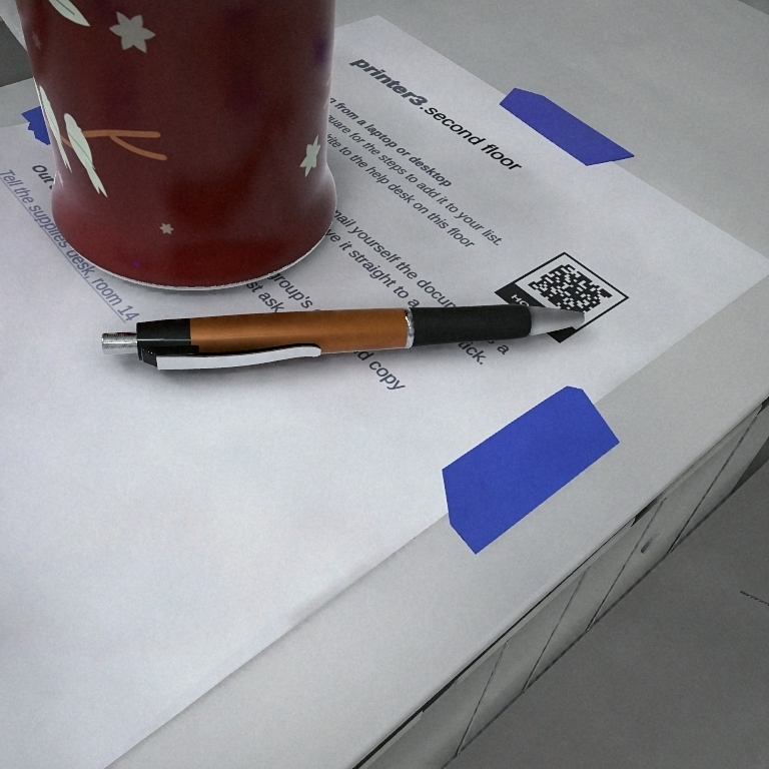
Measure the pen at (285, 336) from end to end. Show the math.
Real span ≈ 14.0 cm
Endpoints: (102, 349), (584, 316)
Span in pixels = √((584 − 102)² + (349 − 316)²) = 483 px
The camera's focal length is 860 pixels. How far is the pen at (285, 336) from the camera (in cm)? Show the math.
Distance = focal length × real span / span in pixels = 860 × 14.0 / 483 = 24.9 cm
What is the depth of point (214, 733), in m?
0.178
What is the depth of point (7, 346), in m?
0.240
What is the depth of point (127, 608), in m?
0.193
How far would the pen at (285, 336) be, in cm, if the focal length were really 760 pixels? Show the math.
Distance = focal length × real span / span in pixels = 760 × 14.0 / 483 = 22.0 cm
